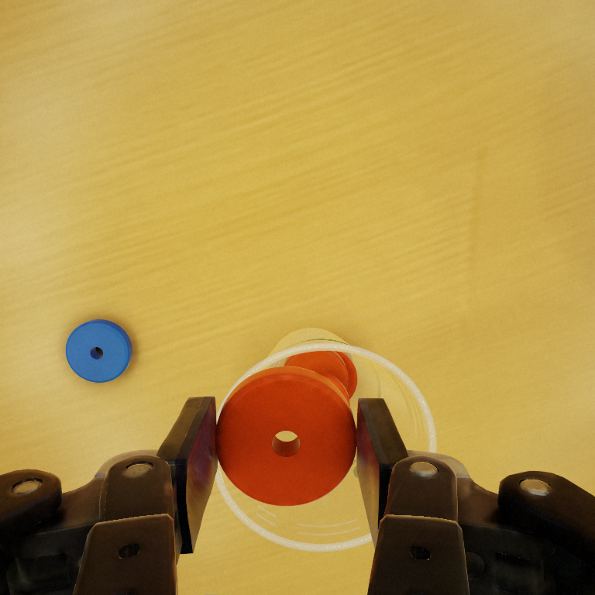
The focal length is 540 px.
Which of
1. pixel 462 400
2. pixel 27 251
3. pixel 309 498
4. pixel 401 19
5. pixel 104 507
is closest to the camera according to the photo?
pixel 104 507

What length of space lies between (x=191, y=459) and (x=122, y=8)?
0.885ft

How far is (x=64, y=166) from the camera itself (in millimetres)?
308

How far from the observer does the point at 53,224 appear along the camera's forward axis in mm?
314

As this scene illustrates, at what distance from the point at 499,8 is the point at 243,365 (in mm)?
249

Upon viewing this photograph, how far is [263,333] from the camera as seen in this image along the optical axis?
329mm

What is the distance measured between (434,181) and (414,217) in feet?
0.08

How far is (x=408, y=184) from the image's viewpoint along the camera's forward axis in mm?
313

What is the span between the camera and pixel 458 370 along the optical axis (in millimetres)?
336

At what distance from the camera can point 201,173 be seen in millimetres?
310

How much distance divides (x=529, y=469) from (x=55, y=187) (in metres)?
0.34

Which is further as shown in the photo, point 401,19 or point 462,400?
point 462,400

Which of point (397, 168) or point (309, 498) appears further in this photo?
point (397, 168)

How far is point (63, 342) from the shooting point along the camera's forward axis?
1.075ft

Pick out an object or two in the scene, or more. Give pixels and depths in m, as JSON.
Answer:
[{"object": "orange disc", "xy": [325, 458], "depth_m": 0.143}, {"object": "blue disc", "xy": [111, 347], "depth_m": 0.319}]

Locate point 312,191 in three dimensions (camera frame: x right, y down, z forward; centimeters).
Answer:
(0.9, -6.1, 31.3)

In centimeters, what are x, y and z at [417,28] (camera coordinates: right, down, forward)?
(6.6, -14.8, 29.6)

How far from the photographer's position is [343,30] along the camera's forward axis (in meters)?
0.30
